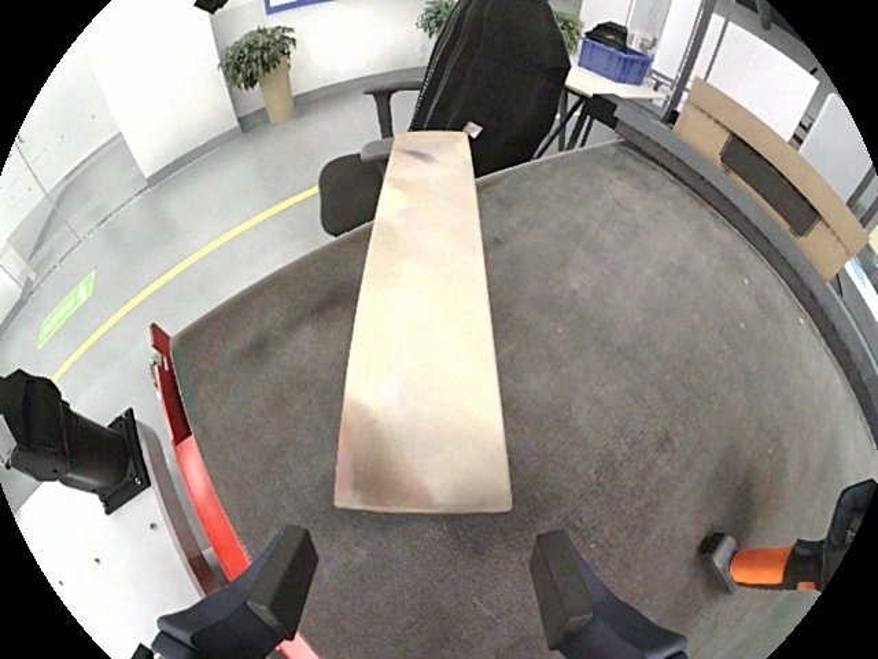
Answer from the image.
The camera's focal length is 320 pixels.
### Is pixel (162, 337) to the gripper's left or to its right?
Easy: left.

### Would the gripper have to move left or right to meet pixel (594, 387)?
Right, no doubt.

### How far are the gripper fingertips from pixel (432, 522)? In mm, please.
123mm away.

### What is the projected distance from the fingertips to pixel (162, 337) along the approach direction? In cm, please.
21.7cm.

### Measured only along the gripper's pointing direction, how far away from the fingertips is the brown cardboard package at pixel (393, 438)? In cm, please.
0.7cm from the fingertips.

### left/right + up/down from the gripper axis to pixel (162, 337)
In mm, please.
Move the gripper 353mm to the left and 31mm up.

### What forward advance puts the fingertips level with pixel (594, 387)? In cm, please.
It's 17.0cm.

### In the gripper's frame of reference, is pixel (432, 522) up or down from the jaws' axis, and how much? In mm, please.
The up/down move of the end effector in its own frame that lines it up with pixel (432, 522) is 80mm down.

